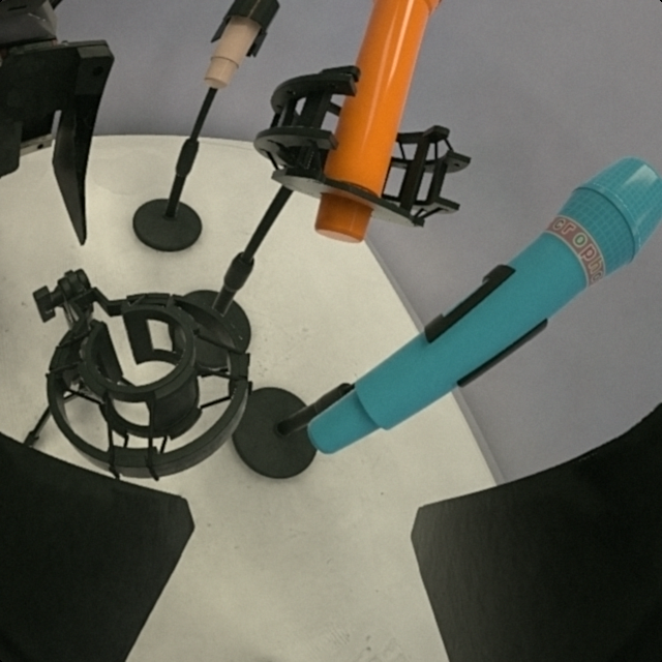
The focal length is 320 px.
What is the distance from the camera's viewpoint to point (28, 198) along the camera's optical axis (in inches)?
11.64

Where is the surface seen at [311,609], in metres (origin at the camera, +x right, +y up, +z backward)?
(-0.022, -0.324, -0.274)

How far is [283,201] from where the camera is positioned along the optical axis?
0.749ft

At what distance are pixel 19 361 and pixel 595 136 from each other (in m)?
0.85

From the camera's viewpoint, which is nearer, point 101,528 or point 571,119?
point 101,528

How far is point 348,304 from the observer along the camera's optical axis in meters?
0.56

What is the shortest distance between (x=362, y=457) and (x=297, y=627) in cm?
24.6

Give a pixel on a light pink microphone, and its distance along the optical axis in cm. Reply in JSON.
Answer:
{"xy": [232, 47], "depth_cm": 19.6}

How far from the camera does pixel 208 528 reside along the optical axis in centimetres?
27.4

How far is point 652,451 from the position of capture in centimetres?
1.5

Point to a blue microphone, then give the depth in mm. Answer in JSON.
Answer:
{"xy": [632, 194], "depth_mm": 92}

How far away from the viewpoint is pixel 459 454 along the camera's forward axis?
1.747 ft

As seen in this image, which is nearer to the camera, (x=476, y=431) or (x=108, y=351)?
(x=108, y=351)

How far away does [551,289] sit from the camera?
114 mm

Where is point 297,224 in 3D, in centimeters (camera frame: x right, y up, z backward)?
(-6.4, 20.2, -58.8)

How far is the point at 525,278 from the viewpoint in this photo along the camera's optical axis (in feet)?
0.39

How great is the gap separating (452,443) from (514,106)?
2.061 ft

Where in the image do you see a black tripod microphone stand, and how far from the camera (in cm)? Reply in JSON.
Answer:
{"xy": [96, 371], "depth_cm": 10.0}

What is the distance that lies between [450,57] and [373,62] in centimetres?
56.6

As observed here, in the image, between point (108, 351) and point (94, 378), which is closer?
point (94, 378)
